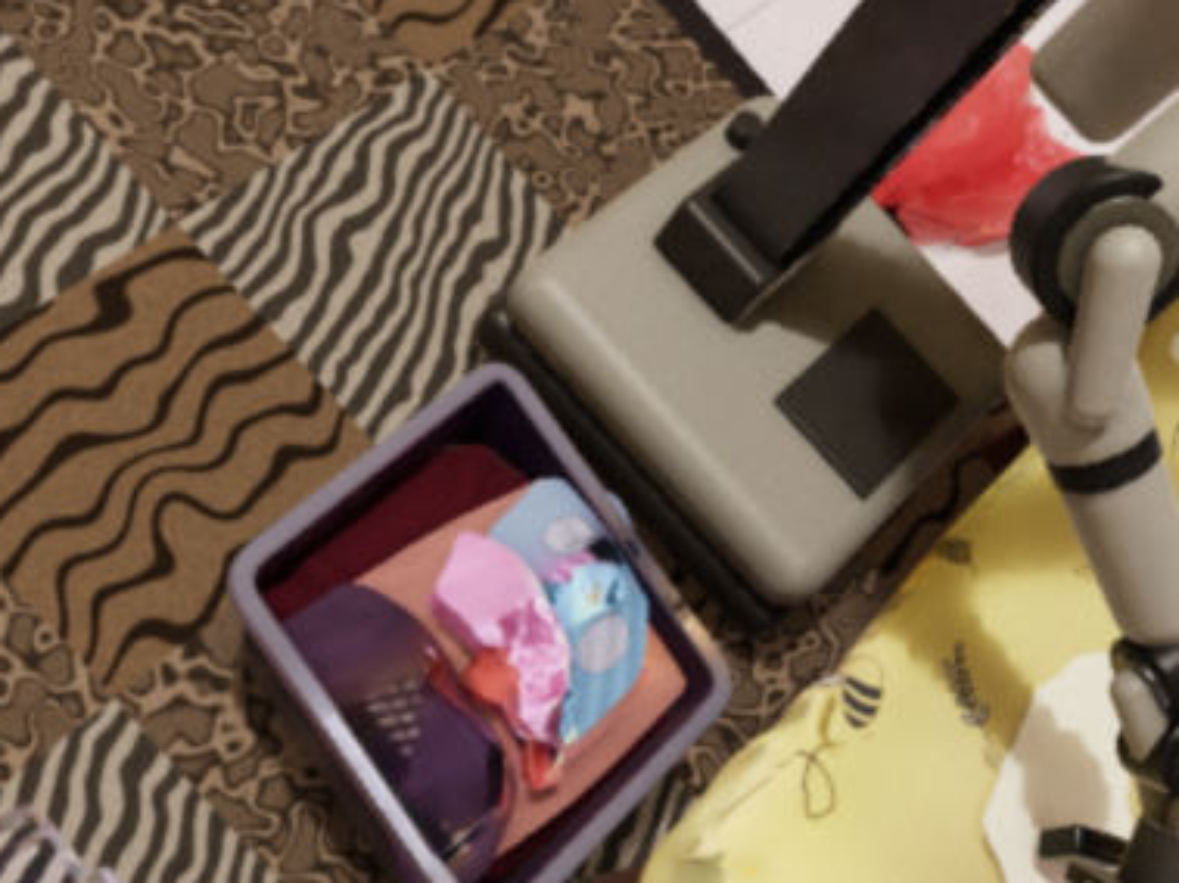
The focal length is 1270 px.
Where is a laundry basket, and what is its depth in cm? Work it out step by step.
Pixel: (502, 396)
Edge pixels: (344, 469), (607, 836)
Size in pixels = sqrt((607 - 344)**2 + (836 - 469)**2) = 452 px
Actual size ~ 41.0 cm
Depth = focal length * actual size / size in pixels = 1270 * 41.0 / 452 = 115.2 cm
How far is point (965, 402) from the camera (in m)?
1.47
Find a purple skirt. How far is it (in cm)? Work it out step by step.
Pixel: (458, 778)
Edge pixels: (329, 591), (501, 839)
Size in pixels = sqrt((501 - 329)**2 + (839 - 591)**2) = 302 px
Actual size ~ 27.2 cm
Depth = focal length * actual size / size in pixels = 1270 * 27.2 / 302 = 114.4 cm
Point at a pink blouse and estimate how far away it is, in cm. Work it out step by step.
Pixel: (514, 626)
Edge pixels: (451, 556), (565, 691)
Size in pixels = sqrt((565 - 451)**2 + (691 - 556)**2) = 177 px
Actual size ~ 16.3 cm
Depth = focal length * actual size / size in pixels = 1270 * 16.3 / 177 = 117.0 cm
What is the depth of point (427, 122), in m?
1.58
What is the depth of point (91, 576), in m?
1.29
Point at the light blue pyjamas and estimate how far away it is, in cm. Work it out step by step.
Pixel: (598, 666)
Edge pixels: (537, 482), (616, 702)
Size in pixels = sqrt((616 - 537)**2 + (702 - 482)**2) = 234 px
Actual size ~ 22.9 cm
Depth = focal length * actual size / size in pixels = 1270 * 22.9 / 234 = 124.3 cm
